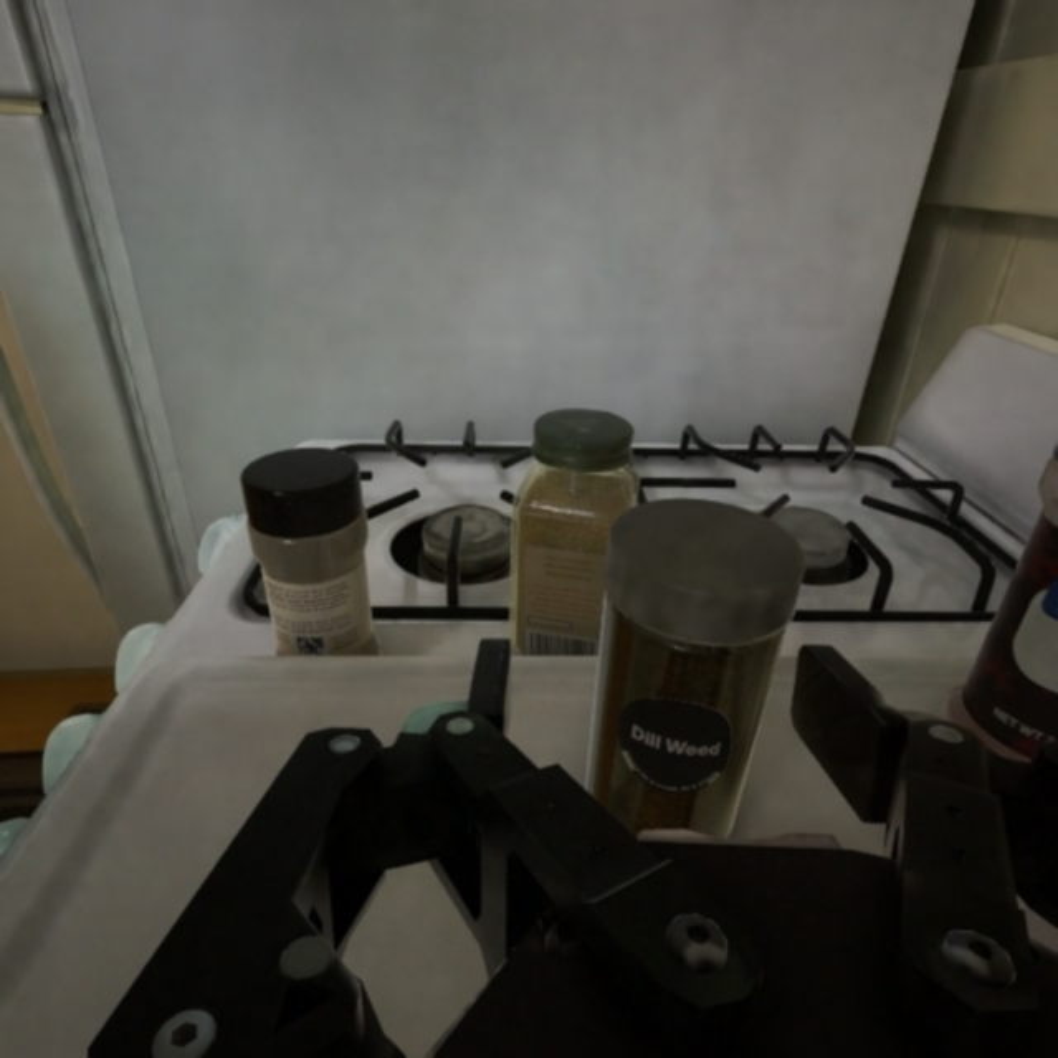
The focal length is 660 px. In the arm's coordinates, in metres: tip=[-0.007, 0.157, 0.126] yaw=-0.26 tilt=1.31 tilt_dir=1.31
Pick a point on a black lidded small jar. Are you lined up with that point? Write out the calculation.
Black lidded small jar: pixel (305, 587)
Going straight down, the gripper lands at: (625, 804)
Error right in the picture ≈ -0.116 m
Error up in the picture ≈ 0.084 m
Picture right, in the arm's axes = (cos(yaw), sin(yaw)) = (cos(-0.26), sin(-0.26)) = (0.966, -0.257)
Picture up, in the arm's axes = (-sin(yaw), cos(yaw)) = (0.257, 0.966)
Move = error right × picture right + error up × picture up = -0.116 × (0.966, -0.257) + 0.084 × (0.257, 0.966) = (-0.090, 0.111) m
Target = tip + move = (-0.007, 0.157) + (-0.090, 0.111) = (-0.097, 0.268) m
Length of the move = √((-0.090)² + 0.111²) = 0.143 m
Lined up (within 0.02 m)? 0.143 ≥ 0.02, so no
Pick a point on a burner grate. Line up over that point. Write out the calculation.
Burner grate: pixel (923, 491)
Going straight down, the gripper lands at: (625, 804)
Error right in the picture ≈ 0.266 m
Error up in the picture ≈ 0.320 m
Picture right, in the arm's axes = (cos(yaw), sin(yaw)) = (cos(-0.26), sin(-0.26)) = (0.966, -0.257)
Picture up, in the arm's axes = (-sin(yaw), cos(yaw)) = (0.257, 0.966)
Move = error right × picture right + error up × picture up = 0.266 × (0.966, -0.257) + 0.320 × (0.257, 0.966) = (0.339, 0.241) m
Target = tip + move = (-0.007, 0.157) + (0.339, 0.241) = (0.332, 0.398) m
Length of the move = √(0.339² + 0.241²) = 0.416 m
Lined up before the move (within 0.02 m)? 0.416 ≥ 0.02, so no
